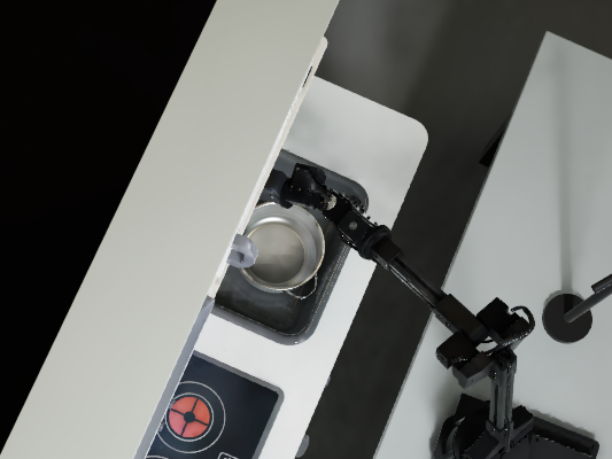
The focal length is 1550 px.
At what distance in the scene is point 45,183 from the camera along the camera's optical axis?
2.579m

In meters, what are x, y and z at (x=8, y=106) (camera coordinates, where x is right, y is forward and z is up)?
(-0.499, 2.605, 0.207)

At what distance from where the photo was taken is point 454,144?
8.835 ft

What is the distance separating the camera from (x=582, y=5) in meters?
2.792

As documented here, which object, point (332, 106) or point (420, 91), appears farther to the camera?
point (420, 91)

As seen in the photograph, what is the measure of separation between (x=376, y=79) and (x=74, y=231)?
58.8 cm

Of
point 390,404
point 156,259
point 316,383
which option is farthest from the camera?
point 390,404

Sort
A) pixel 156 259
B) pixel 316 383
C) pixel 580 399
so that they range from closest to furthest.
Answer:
pixel 156 259 < pixel 316 383 < pixel 580 399

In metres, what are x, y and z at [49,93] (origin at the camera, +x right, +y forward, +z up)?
(-0.432, 2.620, 0.230)

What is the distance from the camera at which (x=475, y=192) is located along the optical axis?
267.5 centimetres

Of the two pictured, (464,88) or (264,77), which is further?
(464,88)

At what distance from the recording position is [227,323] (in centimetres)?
199.8

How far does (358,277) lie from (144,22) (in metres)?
0.840

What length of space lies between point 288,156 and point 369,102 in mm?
138

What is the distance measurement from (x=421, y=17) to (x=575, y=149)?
1.951 ft

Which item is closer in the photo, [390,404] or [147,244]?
[147,244]

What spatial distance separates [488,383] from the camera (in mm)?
2140

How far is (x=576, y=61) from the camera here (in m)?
2.282

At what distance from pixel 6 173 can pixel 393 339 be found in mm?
700

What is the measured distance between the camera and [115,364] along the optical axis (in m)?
1.566

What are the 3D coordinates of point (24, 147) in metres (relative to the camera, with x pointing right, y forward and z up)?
(-0.469, 2.590, 0.137)

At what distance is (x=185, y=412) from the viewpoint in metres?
1.958

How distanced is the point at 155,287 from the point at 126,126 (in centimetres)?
106.7
